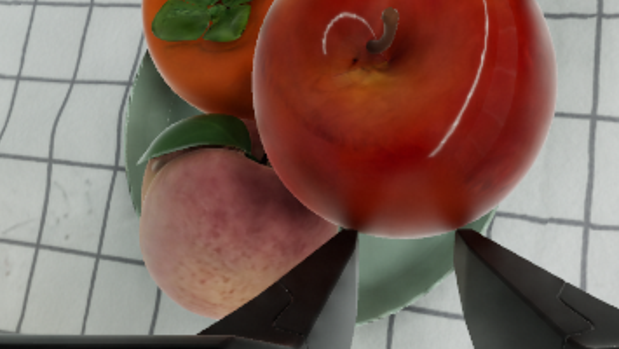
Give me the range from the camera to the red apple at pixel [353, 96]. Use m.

Roughly 0.08 meters.

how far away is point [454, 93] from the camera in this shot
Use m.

Roughly 0.07 meters.

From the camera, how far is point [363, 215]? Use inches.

Roughly 4 inches.

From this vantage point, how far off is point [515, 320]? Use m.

Roughly 0.07 meters.

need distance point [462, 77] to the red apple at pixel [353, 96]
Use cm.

Roughly 2 centimeters.

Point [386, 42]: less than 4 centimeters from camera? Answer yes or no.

No.

